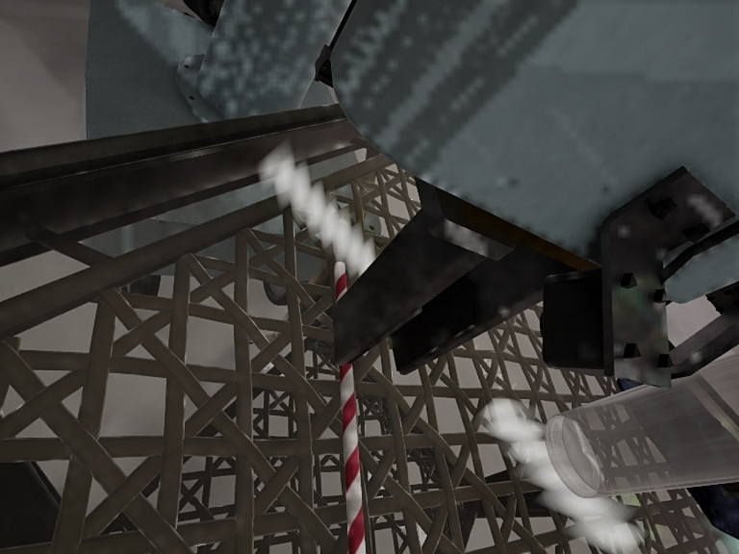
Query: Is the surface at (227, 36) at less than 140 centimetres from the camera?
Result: Yep
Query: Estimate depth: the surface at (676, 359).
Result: 21.4 centimetres
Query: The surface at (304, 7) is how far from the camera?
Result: 55.7 centimetres
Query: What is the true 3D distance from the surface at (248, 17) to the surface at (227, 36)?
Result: 5.4 centimetres
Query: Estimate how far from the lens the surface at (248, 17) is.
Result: 57.3 centimetres
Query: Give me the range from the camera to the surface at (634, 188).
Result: 8.5 centimetres
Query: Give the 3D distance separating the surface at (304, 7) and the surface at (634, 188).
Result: 61.9 centimetres
